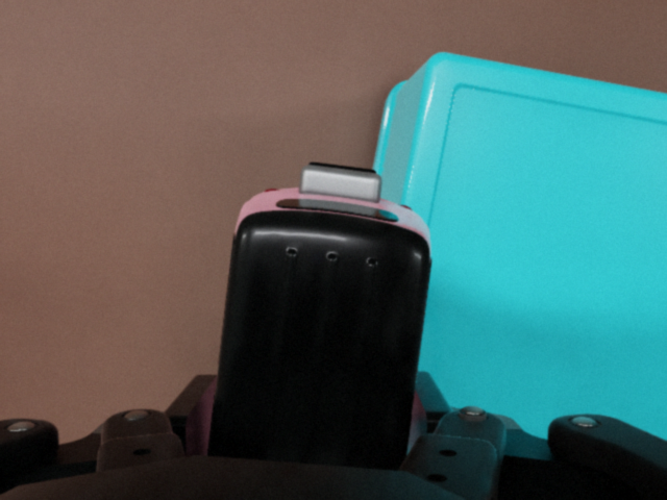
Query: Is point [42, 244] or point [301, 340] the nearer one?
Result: Point [301, 340].
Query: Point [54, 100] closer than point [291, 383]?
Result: No.
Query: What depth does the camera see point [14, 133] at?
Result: 34.9 cm.
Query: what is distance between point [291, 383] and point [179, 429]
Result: 2.3 cm.
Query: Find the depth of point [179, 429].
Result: 12.5 cm.
